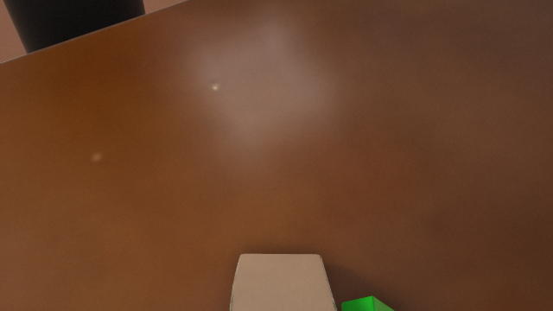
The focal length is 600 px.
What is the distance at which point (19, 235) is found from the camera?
0.400 m

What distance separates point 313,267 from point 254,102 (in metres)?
0.159

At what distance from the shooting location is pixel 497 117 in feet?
1.531

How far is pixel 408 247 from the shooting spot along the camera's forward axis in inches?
15.84

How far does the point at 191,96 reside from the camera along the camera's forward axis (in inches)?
18.55

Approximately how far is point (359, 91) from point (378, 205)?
4.08 inches

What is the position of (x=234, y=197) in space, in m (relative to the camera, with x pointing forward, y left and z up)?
(0.421, 0.029, -0.029)

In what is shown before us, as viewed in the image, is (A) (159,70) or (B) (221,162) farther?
(A) (159,70)

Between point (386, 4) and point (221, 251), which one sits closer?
point (221, 251)

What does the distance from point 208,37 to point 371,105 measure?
14.9 centimetres

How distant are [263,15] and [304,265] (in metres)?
0.250

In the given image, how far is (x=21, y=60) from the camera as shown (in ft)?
1.601

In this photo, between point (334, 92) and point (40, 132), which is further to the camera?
point (334, 92)

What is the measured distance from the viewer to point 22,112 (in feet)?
1.502

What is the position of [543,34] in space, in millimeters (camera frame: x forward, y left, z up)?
(520, -230, 105)

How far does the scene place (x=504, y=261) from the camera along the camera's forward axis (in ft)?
1.307

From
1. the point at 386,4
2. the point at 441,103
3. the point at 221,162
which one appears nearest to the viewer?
the point at 221,162

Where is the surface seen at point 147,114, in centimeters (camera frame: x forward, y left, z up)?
(46.0, 9.8, 3.1)

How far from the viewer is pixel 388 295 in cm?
38.3

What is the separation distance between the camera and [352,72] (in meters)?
0.489

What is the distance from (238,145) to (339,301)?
0.449 feet

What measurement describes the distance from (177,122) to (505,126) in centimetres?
25.0

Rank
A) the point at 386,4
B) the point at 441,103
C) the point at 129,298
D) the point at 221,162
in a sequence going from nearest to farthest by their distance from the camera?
the point at 129,298 < the point at 221,162 < the point at 441,103 < the point at 386,4
